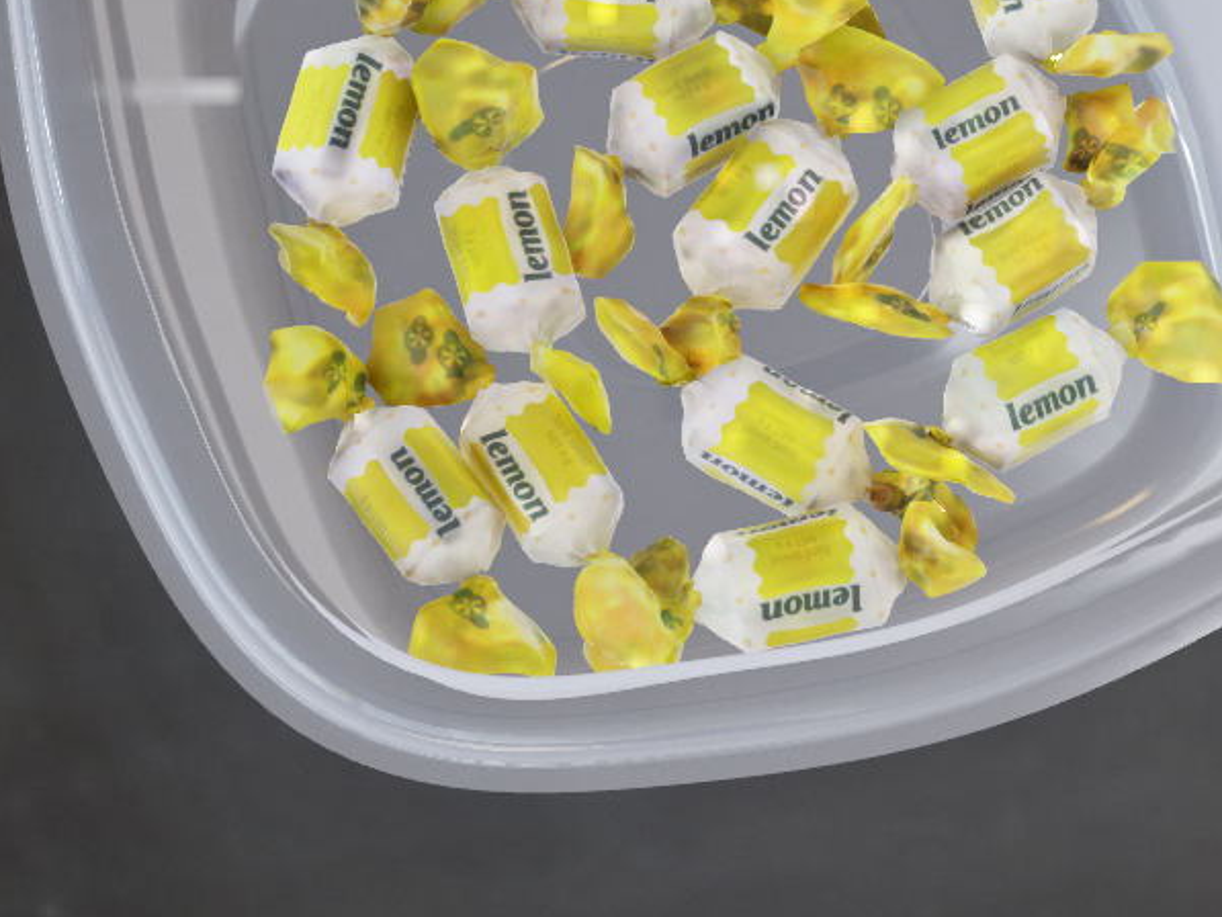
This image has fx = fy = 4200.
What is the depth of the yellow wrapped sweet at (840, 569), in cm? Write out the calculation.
True size: about 4.0 cm
Edges: (659, 603), (961, 548)
Size in pixels = sqrt((961 - 659)^2 + (603 - 548)^2) = 307 px
Depth = focal length * true size / size in pixels = 4200 * 4.0 / 307 = 54.7 cm
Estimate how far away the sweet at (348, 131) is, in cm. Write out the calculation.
True size: about 1.7 cm
Edges: (287, 117), (411, 147)
Size in pixels = sqrt((411 - 287)^2 + (147 - 117)^2) = 128 px
Depth = focal length * true size / size in pixels = 4200 * 1.7 / 128 = 55.8 cm
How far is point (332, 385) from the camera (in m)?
0.545
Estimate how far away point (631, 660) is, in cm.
53.4
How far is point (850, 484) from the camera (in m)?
0.548
